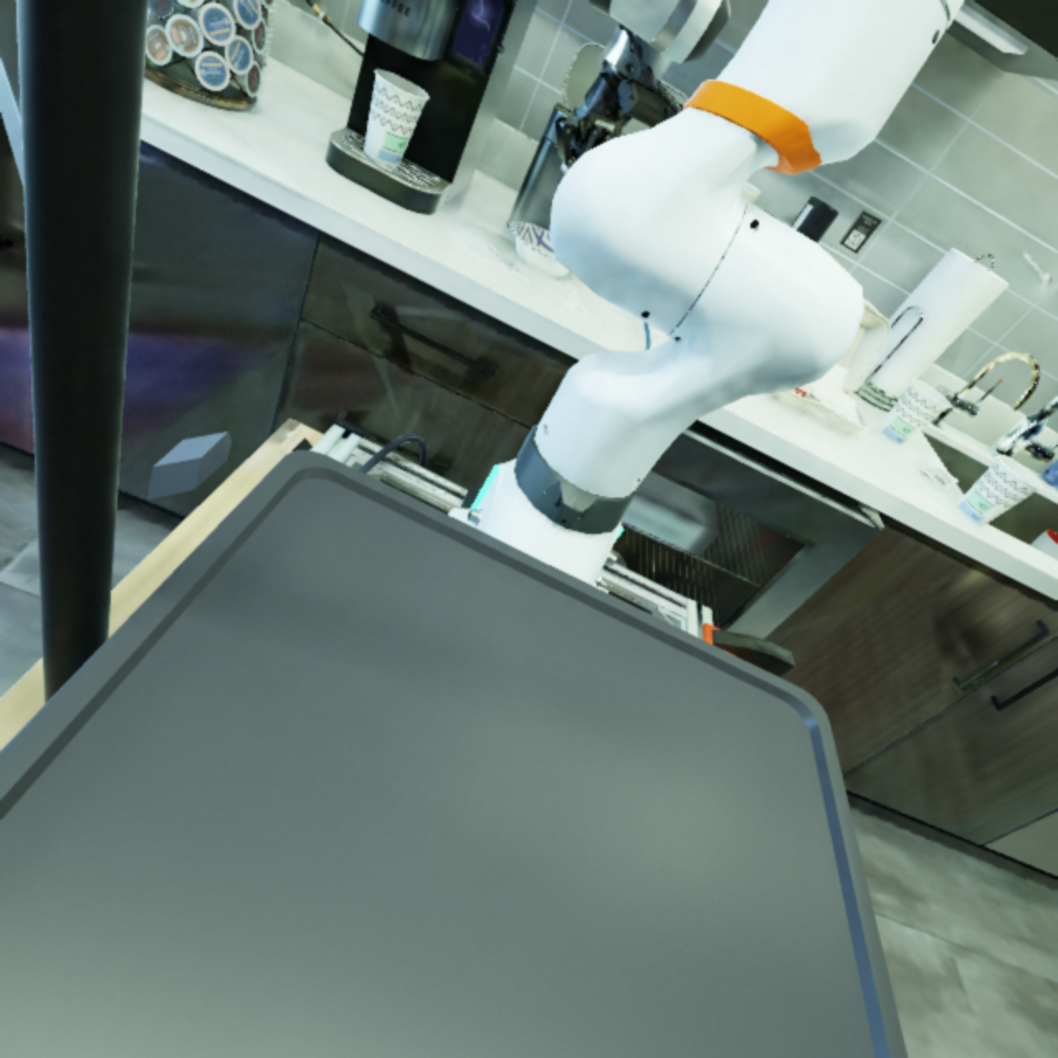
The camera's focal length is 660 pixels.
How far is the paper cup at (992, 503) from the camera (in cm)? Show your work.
Physical size ≈ 13.4 cm
Edges: (975, 523), (1024, 467)
Size in the image = √((1024 - 975)² + (523 - 467)²) = 74 px
Distance from the camera = focal length × physical size / size in the image = 660 × 13.4 / 74 = 119.5 cm
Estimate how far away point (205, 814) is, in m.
0.286
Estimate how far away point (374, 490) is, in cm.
47.2
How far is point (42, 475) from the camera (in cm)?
29.1
